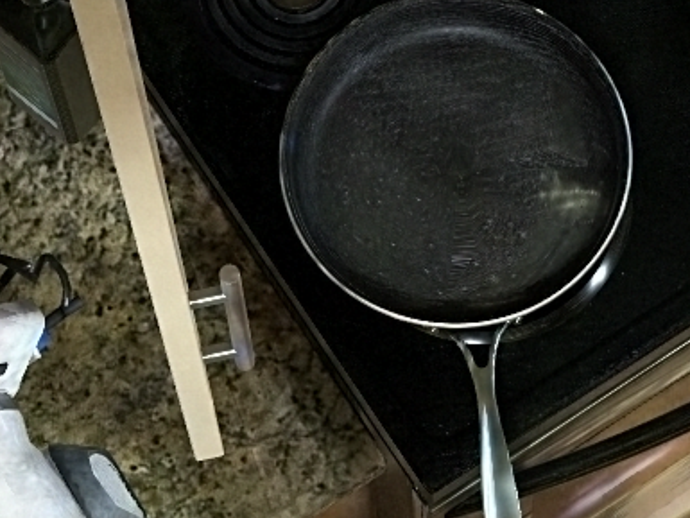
The real-world distance between pixel [689, 384] and pixel [198, 140] is approximately 0.5 meters.
Ranking pixel [17, 493] and the black frying pan near [414, 126] by depth, the farther comes out as the black frying pan near [414, 126].
The segment joining the black frying pan near [414, 126] and pixel [174, 69] has a length of 0.2 meters.
